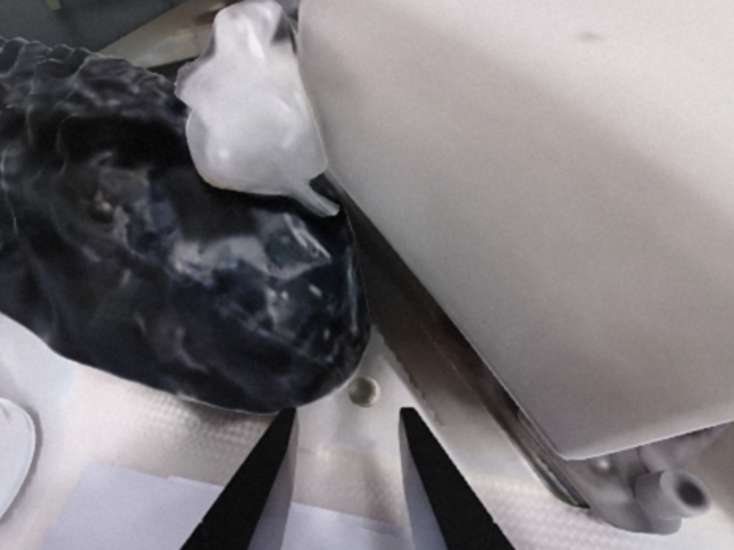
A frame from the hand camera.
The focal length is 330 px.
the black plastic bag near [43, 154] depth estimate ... 5.6 inches
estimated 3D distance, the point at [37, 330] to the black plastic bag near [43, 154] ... 3.1 inches
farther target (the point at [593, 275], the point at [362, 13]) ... the point at [362, 13]
